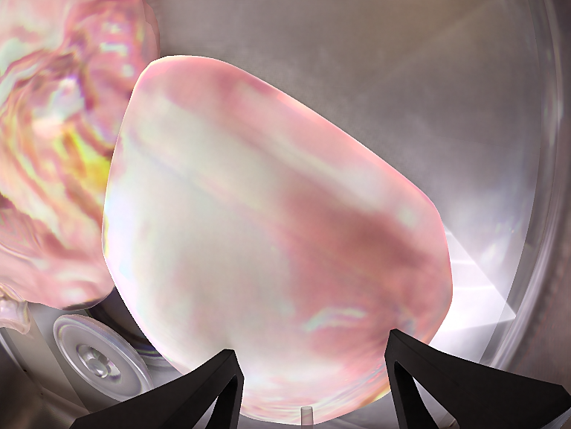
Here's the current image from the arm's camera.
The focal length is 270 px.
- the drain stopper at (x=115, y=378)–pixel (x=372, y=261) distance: 19.2cm
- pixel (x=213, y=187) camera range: 8.0cm
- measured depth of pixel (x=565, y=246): 8.5cm
